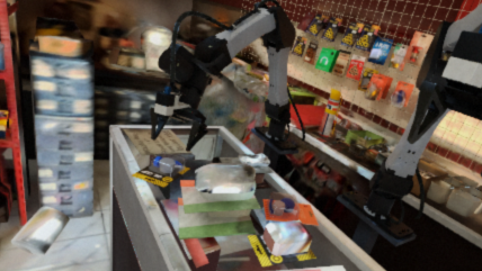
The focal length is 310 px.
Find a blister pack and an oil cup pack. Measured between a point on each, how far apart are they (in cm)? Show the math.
Blister pack: pixel (225, 196), depth ≈ 59.0 cm
Oil cup pack: pixel (155, 174), depth ≈ 74.6 cm
Difference across the image ≈ 20.5 cm
Depth difference = 74.6 − 59.0 = 15.6 cm
Distance = √(difference across the image² + depth difference²) = √(20.5² + 15.6²) = 25.8 cm
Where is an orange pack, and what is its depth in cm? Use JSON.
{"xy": [399, 100], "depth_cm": 149.6}
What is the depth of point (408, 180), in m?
0.71
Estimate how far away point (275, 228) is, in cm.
59.2
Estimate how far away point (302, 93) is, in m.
1.93
